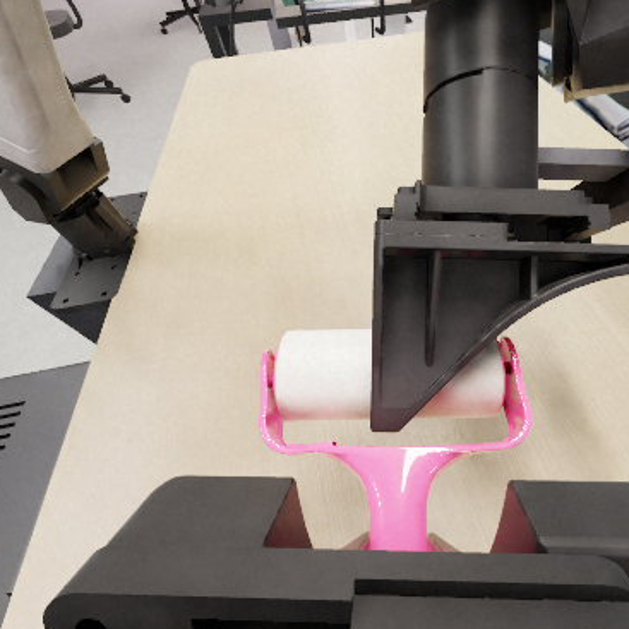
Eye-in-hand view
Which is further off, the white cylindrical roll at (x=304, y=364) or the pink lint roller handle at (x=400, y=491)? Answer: white cylindrical roll
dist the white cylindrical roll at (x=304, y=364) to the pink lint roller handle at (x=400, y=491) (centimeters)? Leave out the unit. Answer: 6.3
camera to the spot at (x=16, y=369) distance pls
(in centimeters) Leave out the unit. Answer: 144.2
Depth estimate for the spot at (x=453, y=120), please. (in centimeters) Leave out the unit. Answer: 13.7
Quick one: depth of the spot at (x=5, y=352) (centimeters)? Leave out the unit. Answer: 150.0
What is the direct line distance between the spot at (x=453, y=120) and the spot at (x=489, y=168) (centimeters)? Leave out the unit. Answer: 2.9
